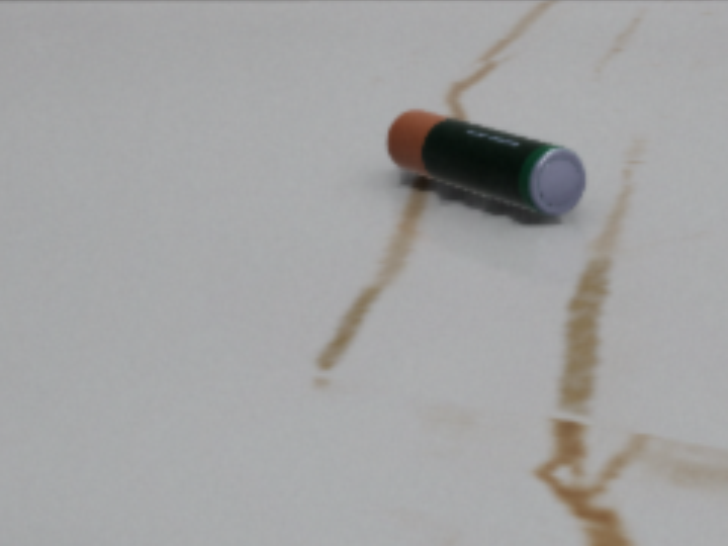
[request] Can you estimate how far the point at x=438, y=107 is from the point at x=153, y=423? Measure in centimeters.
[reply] 18.0
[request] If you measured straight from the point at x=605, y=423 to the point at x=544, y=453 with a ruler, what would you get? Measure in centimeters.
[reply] 1.0
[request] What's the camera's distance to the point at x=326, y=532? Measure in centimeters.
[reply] 15.7
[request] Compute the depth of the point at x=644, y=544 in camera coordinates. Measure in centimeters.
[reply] 15.0
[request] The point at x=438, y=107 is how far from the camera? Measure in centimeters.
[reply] 35.5
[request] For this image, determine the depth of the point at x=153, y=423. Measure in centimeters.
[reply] 18.6
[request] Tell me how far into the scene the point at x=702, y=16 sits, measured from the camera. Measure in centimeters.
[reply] 46.6
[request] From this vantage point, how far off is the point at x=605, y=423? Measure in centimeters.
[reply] 17.8
